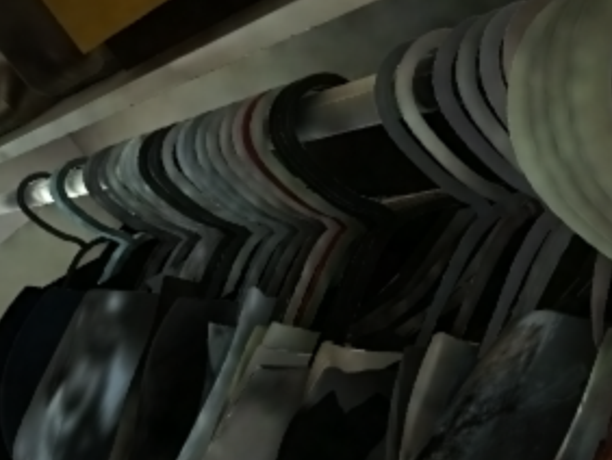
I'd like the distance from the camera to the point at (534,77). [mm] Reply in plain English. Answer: Close to 169 millimetres.
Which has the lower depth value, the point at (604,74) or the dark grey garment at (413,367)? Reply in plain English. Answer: The point at (604,74) is nearer.
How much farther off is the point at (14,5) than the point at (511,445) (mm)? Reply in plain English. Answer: About 326 millimetres further away.
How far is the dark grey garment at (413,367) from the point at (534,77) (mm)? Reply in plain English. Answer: About 253 millimetres apart.
